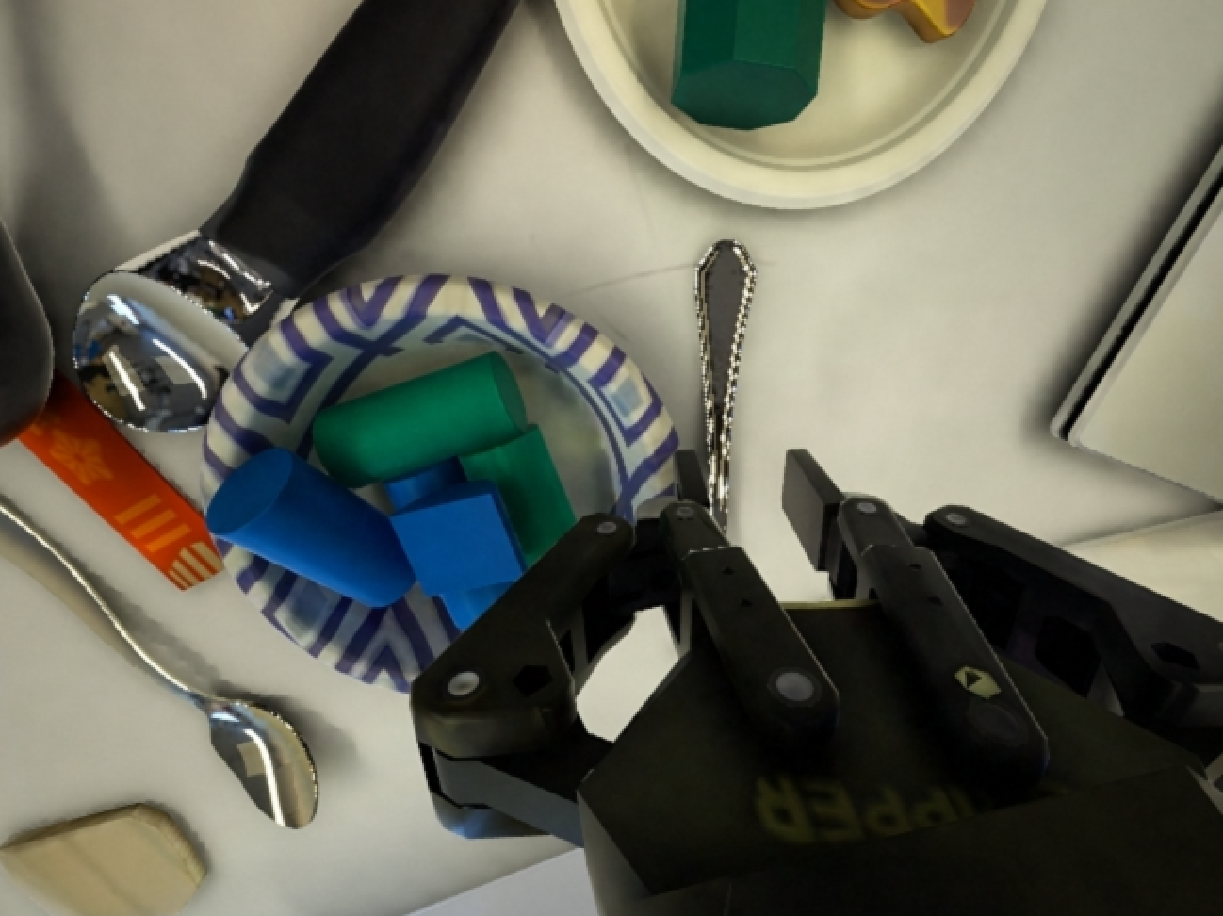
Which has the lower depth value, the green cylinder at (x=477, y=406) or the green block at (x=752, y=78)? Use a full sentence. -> Depth-wise, of the green cylinder at (x=477, y=406) and the green block at (x=752, y=78), the nearer is the green block.
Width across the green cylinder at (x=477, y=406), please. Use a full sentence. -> The green cylinder at (x=477, y=406) is roughly 2.8 centimeters across.
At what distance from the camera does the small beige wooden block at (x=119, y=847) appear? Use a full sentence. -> The small beige wooden block at (x=119, y=847) sits 24.0 centimeters from the camera.
